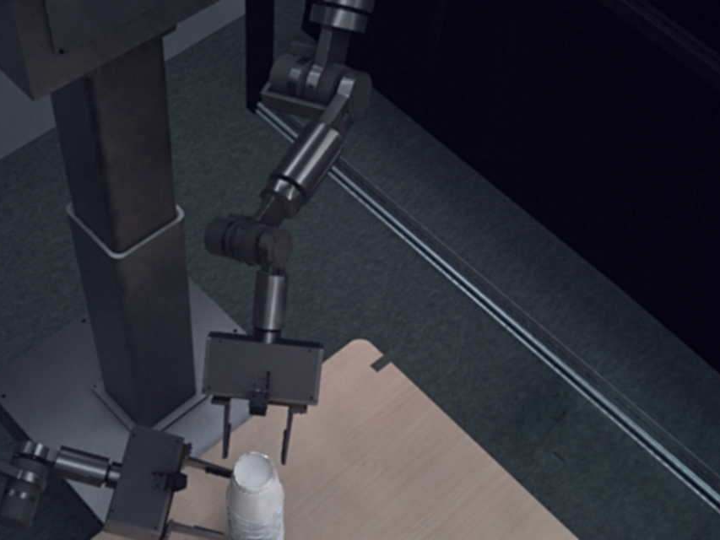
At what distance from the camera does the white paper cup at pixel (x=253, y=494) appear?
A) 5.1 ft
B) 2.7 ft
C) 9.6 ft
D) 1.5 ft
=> A
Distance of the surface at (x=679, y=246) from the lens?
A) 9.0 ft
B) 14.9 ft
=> A
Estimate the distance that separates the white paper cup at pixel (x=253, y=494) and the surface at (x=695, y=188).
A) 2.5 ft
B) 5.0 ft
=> B
